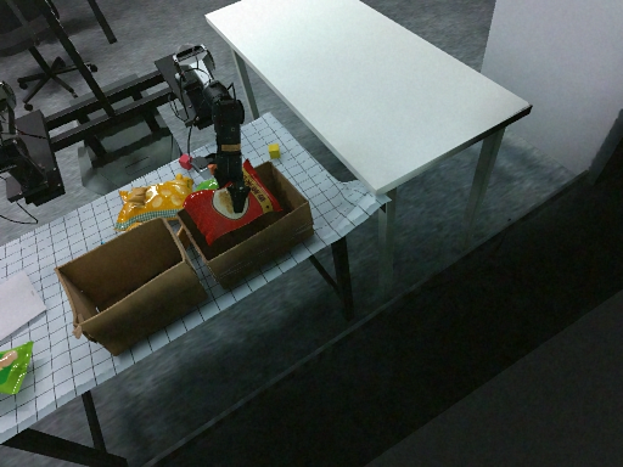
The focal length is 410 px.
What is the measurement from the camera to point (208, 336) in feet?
6.161

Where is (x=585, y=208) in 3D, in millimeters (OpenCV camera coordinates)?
(1335, -121, 2013)

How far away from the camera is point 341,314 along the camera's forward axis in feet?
6.087

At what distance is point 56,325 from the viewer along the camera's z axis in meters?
1.136

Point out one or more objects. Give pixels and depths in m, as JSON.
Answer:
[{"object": "brown cardboard box", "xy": [118, 271], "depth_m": 1.110}, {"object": "red snack bag", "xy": [218, 208], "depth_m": 1.024}]

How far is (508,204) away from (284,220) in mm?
1477

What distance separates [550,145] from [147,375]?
229.2 centimetres

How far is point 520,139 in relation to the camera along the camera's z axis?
234.2 cm

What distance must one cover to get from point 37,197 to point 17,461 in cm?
112.0

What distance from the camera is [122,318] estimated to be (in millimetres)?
962

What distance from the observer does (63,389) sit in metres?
1.014

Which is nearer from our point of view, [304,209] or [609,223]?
[304,209]

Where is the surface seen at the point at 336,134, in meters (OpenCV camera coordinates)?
(0.081, -0.323, 1.349)

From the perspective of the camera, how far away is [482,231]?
201.3cm

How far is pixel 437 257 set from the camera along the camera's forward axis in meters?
1.963

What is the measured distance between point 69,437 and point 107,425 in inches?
6.19

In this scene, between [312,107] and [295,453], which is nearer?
[312,107]

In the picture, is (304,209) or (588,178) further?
(588,178)
